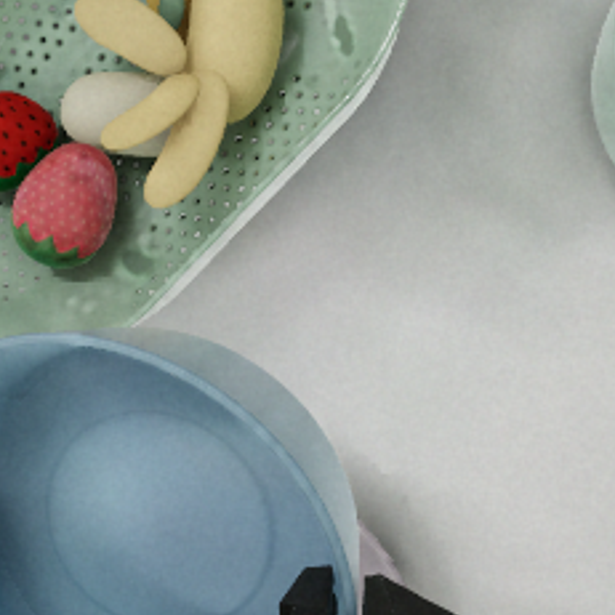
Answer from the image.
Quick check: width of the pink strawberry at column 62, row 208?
43 millimeters
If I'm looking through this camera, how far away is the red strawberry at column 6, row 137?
332 millimeters
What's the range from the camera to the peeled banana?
325 millimeters
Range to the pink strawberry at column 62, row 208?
326 millimeters
